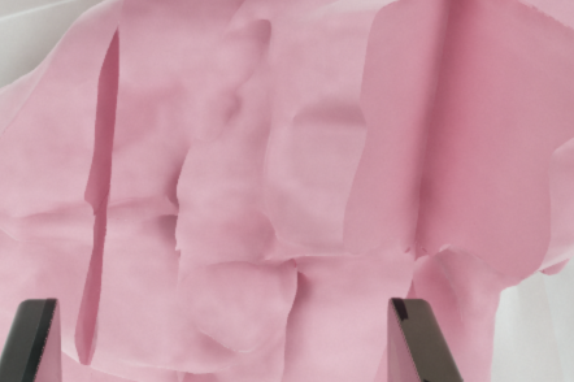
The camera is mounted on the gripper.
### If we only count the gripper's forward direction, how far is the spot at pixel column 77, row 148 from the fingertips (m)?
0.038 m.

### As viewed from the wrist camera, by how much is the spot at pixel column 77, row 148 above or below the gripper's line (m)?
Up by 0.021 m.

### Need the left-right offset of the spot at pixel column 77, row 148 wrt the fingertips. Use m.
Left by 0.028 m.

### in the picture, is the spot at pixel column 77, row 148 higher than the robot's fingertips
Yes.

